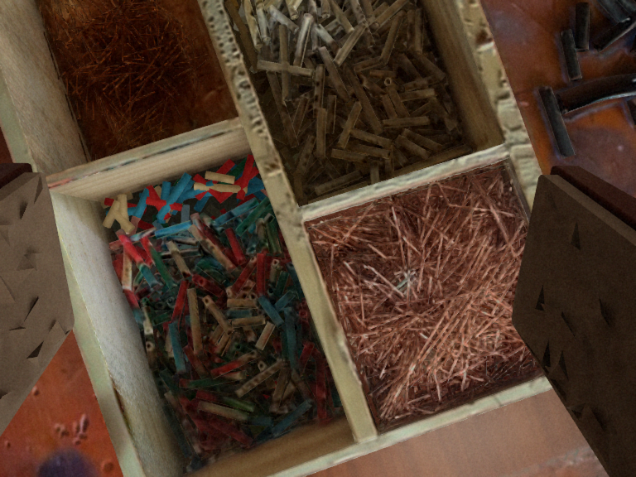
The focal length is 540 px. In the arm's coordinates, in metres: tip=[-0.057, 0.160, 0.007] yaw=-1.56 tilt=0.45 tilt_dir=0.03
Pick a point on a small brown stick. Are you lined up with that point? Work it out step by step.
Small brown stick: at (357, 84)
Going straight down, the gripper lands at: (300, 249)
Error right in the image: about 0.019 m
Error up in the image: about 0.054 m
Image right, in the arm's axes = (cos(yaw), sin(yaw)) = (cos(-1.56), sin(-1.56)) = (0.011, -1.000)
Image up, in the arm's axes = (-sin(yaw), cos(yaw)) = (1.000, 0.011)
Move = error right * image right + error up * image up = 0.019 * (0.011, -1.000) + 0.054 * (1.000, 0.011) = (0.054, -0.018) m
Target = tip + move = (-0.057, 0.160) + (0.054, -0.018) = (-0.003, 0.142) m
Length of the move = sqrt(0.054^2 + (-0.018)^2) = 0.057 m
Lined up (within 0.02 m)? 0.057 >= 0.02, so no
